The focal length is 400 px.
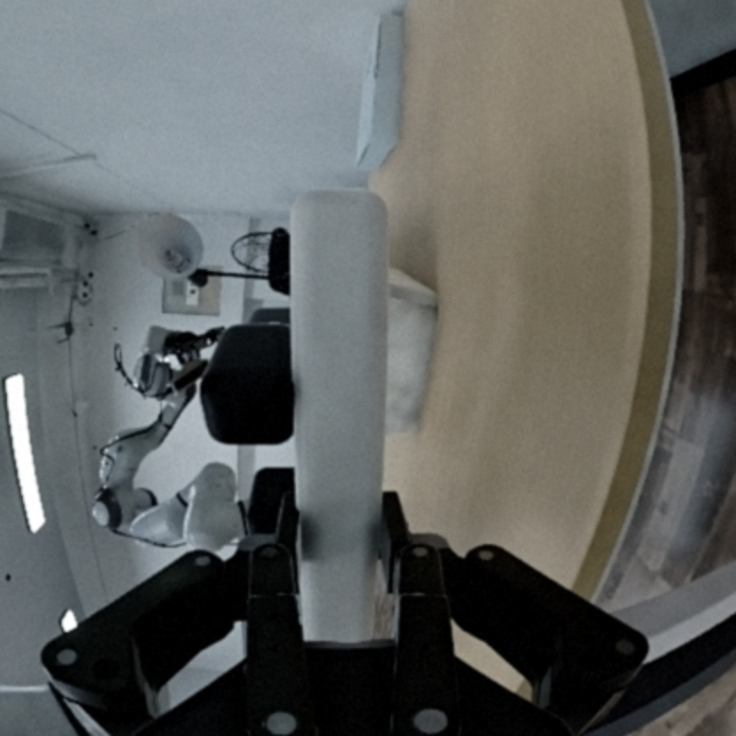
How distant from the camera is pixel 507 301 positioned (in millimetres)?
301

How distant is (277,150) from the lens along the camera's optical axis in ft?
5.524

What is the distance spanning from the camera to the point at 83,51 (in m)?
0.668

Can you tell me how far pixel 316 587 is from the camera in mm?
133

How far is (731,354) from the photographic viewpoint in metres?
0.651

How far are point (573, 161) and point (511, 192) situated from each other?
0.085m

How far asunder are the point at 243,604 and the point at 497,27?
46.4 cm

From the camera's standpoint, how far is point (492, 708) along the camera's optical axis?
0.055 meters

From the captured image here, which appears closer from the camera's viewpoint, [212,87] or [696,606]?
[696,606]

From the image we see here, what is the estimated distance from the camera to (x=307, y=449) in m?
0.123

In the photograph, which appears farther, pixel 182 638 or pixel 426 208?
pixel 426 208

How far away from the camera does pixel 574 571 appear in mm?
186

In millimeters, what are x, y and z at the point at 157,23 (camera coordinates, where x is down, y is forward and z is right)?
(-860, 637, -496)

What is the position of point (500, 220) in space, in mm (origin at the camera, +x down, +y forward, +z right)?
(-123, 312, 113)

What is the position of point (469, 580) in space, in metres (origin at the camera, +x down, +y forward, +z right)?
(0.058, 0.098, 0.029)

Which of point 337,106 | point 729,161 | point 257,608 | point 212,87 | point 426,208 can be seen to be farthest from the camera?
point 337,106

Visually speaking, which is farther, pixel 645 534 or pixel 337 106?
pixel 337 106

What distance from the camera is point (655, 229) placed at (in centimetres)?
15.4

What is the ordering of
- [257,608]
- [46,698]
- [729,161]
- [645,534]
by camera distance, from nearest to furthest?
1. [257,608]
2. [46,698]
3. [729,161]
4. [645,534]

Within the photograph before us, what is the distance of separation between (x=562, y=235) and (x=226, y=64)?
1.169 m

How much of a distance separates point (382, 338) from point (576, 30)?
259mm

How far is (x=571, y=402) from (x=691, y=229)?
3.161ft

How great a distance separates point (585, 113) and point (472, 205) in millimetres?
184
